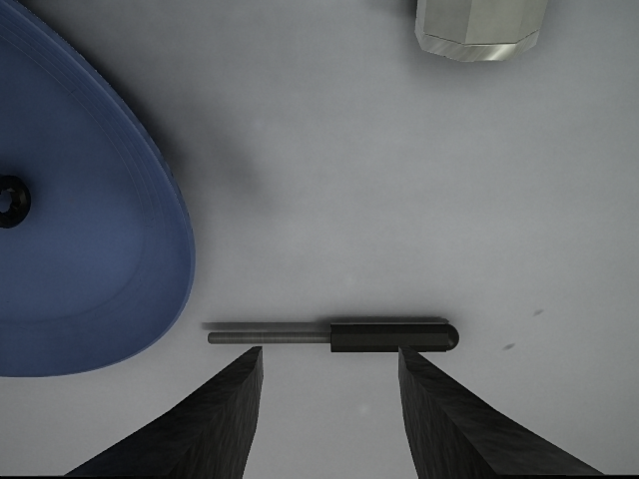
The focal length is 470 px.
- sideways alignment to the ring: 10.6 cm to the left
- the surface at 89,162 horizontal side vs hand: Left
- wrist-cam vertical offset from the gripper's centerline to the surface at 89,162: 4.9 cm up
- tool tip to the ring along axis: 4.4 cm
